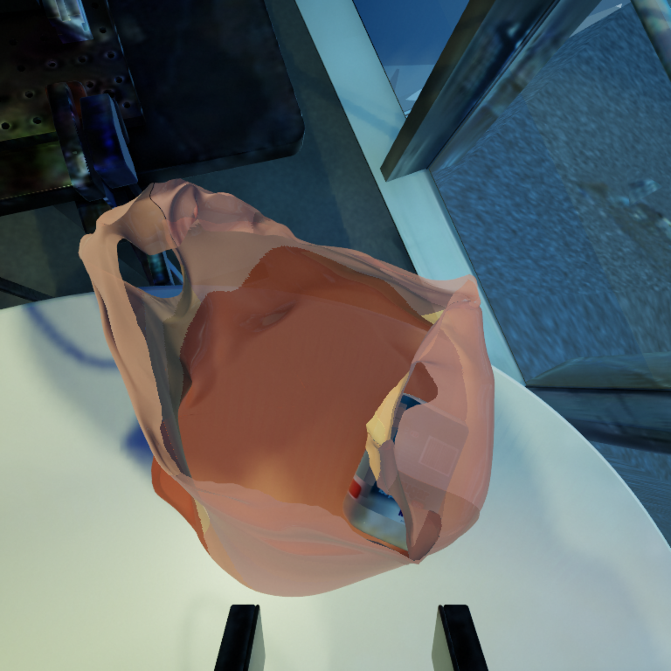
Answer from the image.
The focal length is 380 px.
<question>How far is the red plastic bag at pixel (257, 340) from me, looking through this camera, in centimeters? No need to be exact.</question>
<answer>28</answer>
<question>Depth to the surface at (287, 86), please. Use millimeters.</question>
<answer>395</answer>
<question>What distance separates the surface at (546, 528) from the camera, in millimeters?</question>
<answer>312</answer>
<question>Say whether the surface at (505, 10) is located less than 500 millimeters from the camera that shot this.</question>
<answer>No</answer>
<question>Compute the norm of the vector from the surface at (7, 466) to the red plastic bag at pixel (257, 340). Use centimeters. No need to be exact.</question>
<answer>18</answer>
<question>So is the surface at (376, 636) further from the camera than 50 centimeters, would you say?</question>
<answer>No</answer>
